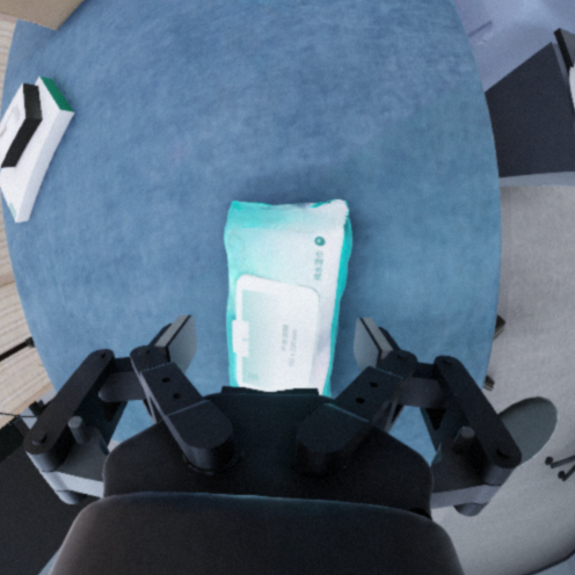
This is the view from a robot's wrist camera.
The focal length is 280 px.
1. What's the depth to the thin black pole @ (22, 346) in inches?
about 22.7 inches
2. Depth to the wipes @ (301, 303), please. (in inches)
about 7.4 inches
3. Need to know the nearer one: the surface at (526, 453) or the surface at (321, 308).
the surface at (321, 308)
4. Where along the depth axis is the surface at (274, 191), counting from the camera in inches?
about 8.8 inches
